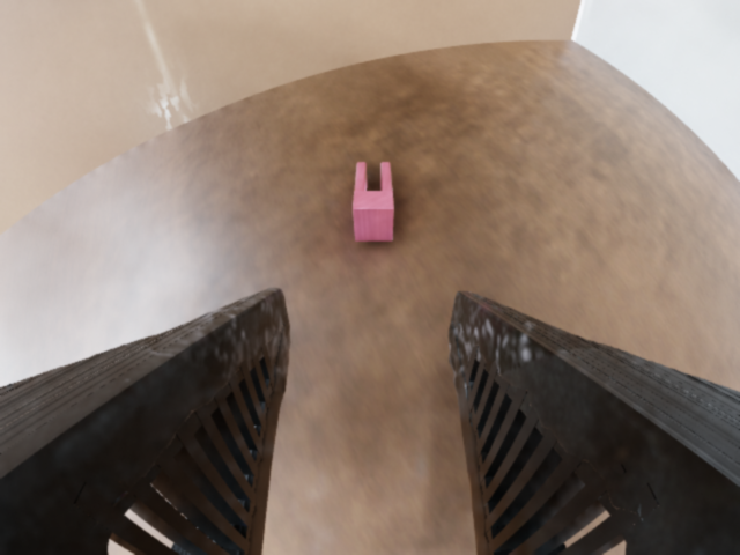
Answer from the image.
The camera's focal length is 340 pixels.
| dist the pink pronged block at 365,216 to the surface at 427,378 | 62 mm |
| the pink pronged block at 365,216 depth (from camera) | 125 mm |
| depth to the surface at 72,117 | 141 mm |
| 3D dist the surface at 208,216 to the surface at 429,227 | 103 mm |
